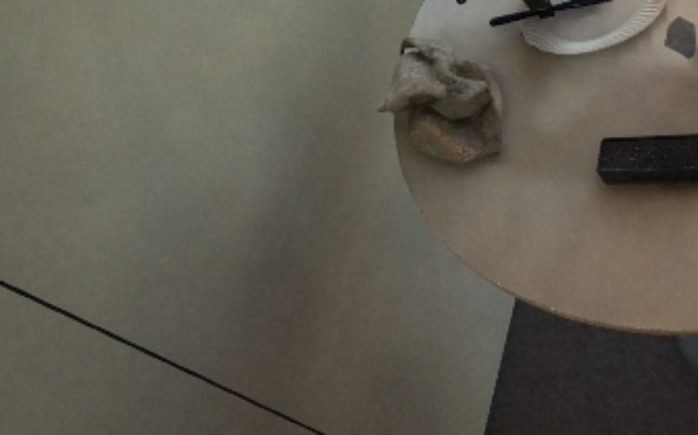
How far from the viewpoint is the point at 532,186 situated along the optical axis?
101.5 cm

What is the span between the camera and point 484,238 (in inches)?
40.11

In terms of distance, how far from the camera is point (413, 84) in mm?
1112

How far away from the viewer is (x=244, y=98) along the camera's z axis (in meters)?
1.31

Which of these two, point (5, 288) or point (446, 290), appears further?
point (446, 290)

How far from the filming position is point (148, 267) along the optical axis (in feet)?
3.84

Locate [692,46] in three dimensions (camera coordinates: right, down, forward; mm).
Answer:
(453, -224, 976)

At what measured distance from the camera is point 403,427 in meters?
1.75

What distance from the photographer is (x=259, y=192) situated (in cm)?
134.7

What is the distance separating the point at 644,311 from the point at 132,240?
2.332 ft

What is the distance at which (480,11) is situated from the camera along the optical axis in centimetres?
122.5

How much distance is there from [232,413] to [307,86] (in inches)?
23.34

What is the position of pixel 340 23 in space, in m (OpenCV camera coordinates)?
(-0.016, -0.386, 1.502)

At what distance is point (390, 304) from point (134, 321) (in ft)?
2.19

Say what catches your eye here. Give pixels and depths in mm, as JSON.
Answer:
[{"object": "cloth", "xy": [451, 119], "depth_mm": 1123}, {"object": "black block", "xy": [688, 161], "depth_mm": 876}]

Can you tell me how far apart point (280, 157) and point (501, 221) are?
504mm

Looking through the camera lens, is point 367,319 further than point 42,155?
Yes

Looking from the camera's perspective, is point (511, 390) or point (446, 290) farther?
point (511, 390)
